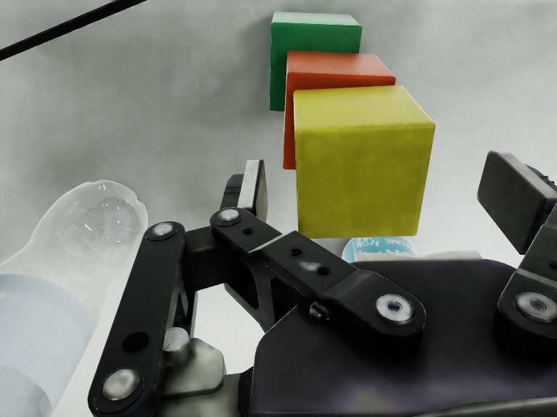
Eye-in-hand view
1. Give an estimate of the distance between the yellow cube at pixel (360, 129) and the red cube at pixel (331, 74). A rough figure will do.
5 centimetres
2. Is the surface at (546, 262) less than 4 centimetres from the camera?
no
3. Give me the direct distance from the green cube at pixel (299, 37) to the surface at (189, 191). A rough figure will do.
16 centimetres
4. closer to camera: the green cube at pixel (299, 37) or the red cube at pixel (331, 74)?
the red cube
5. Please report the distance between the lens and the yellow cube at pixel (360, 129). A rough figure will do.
14 centimetres
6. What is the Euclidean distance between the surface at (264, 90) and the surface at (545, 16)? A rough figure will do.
19 centimetres
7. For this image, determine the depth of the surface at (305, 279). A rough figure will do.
8 centimetres
